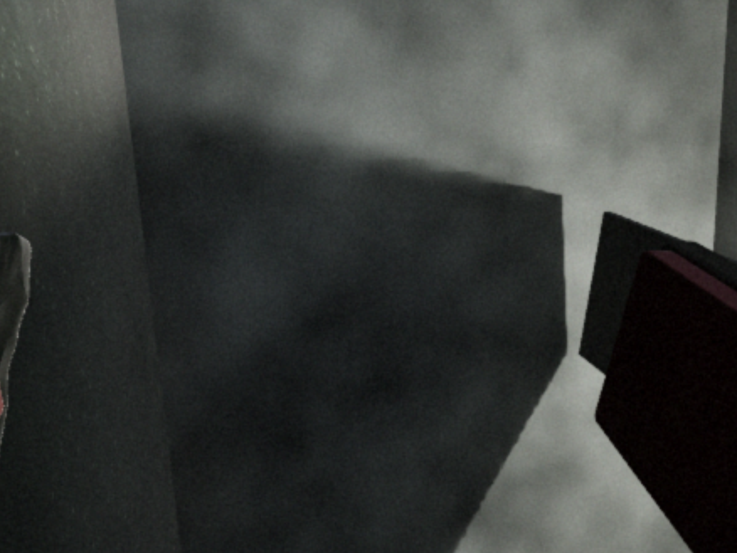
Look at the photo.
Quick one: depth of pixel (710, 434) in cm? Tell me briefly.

Along the camera's viewing axis, pixel (710, 434) is 6cm out.

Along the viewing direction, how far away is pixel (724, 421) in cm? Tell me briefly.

In this image, the depth of pixel (724, 421) is roughly 6cm.

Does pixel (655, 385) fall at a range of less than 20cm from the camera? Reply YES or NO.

YES

